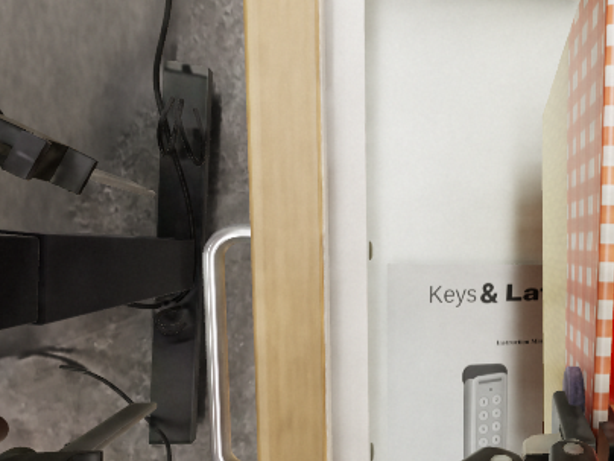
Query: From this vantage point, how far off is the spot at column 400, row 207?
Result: 26.5 cm, roughly.
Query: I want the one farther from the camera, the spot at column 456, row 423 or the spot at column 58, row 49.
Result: The more distant is the spot at column 58, row 49.
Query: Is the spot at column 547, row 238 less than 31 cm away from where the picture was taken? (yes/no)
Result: Yes
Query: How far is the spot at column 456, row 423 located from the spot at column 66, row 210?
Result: My estimate is 91.1 cm.
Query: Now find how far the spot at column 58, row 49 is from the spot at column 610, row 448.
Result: 109.3 cm
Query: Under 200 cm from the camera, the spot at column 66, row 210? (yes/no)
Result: Yes
